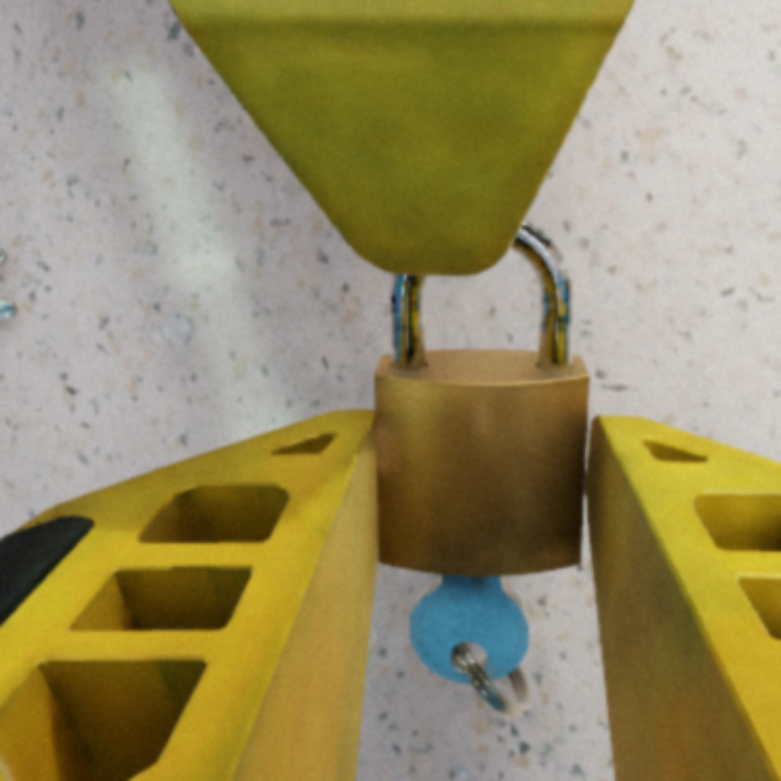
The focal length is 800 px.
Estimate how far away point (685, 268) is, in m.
0.168
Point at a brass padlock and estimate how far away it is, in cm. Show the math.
Position in the image: (516, 466)
Edges: (375, 397), (589, 397)
Span in the image = 589 - 375 = 214 px
Actual span ~ 2.4 cm
Depth = focal length * actual span / span in the image = 800 * 2.4 / 214 = 9.0 cm
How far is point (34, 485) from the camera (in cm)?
19.9
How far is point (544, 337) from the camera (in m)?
0.090
